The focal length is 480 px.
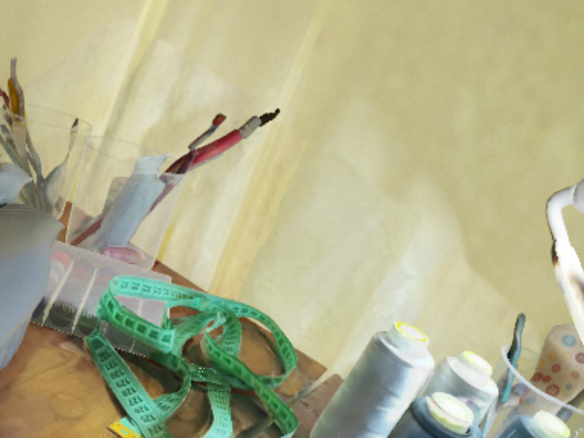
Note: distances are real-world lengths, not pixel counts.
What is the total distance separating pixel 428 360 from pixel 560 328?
191 millimetres

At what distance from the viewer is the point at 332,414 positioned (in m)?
0.321

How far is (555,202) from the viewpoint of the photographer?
304mm

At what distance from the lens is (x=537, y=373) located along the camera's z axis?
39.7 cm

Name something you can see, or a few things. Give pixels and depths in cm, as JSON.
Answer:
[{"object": "green tape measure", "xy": [152, 428], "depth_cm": 27.2}]

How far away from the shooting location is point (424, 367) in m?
0.307

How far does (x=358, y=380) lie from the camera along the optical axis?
31.4 cm

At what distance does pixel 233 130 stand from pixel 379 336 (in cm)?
27.3

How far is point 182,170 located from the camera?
1.582 ft

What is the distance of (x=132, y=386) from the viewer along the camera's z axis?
0.310 m

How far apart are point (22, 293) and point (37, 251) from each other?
0.140ft

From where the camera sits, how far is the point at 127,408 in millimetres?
289

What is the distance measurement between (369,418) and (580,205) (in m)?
0.204

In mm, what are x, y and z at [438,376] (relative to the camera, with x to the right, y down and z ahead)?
(105, 109, 319)

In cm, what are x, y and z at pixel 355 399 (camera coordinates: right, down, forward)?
(4.5, 12.1, 31.1)
